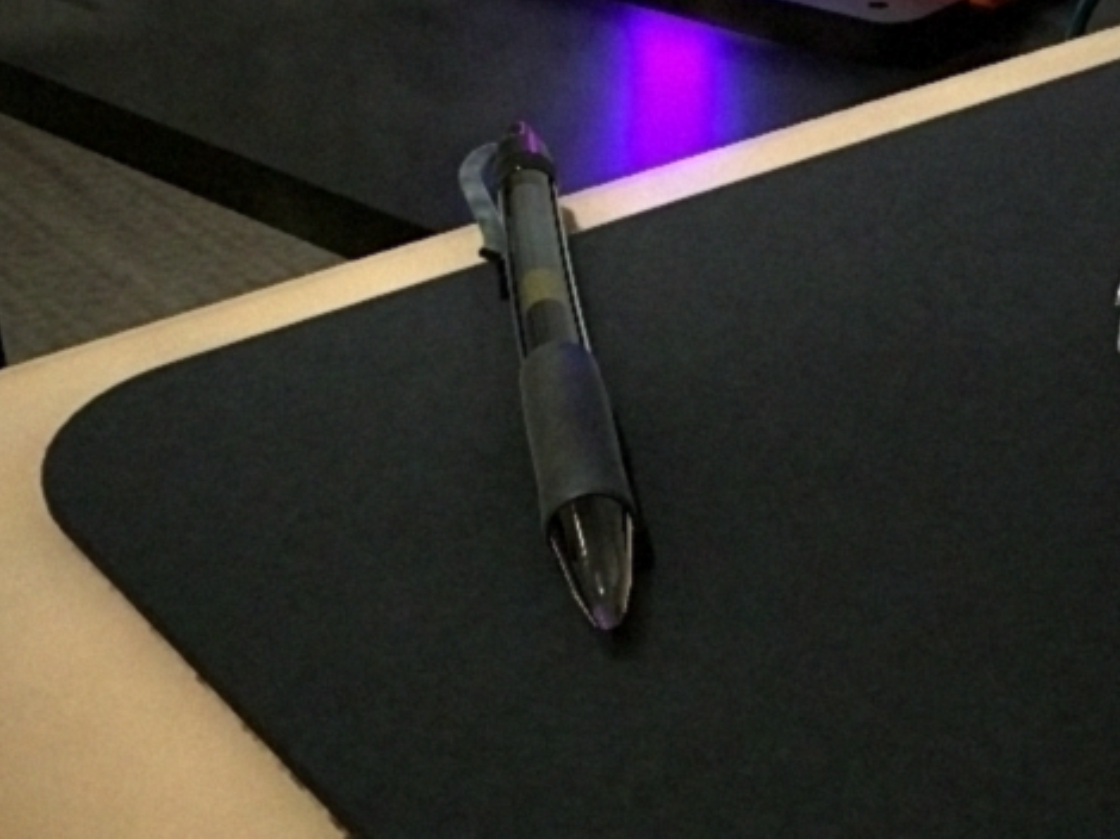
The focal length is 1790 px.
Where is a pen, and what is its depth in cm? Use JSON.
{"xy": [577, 432], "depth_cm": 22.1}
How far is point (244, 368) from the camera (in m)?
0.255
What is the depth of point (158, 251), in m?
2.025
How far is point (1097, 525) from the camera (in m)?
0.225
